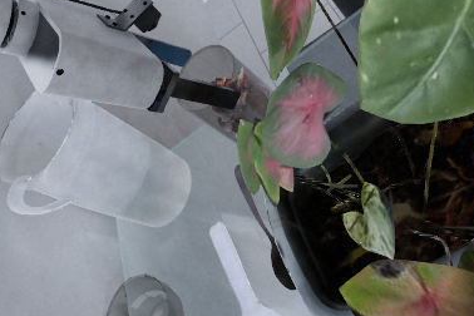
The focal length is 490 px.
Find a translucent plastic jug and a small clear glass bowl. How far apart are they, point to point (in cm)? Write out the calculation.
Translucent plastic jug: pixel (127, 178), depth ≈ 59.2 cm
Small clear glass bowl: pixel (151, 309), depth ≈ 63.1 cm
Offset in the image plane ≈ 17.6 cm
Depth offset = 63.1 - 59.2 = 3.9 cm
Total distance = √(offset in the image plane² + depth offset²) = √(17.6² + 3.9²) = 18.0 cm
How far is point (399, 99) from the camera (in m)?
0.225
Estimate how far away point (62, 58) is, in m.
0.336
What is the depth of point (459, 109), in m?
0.218
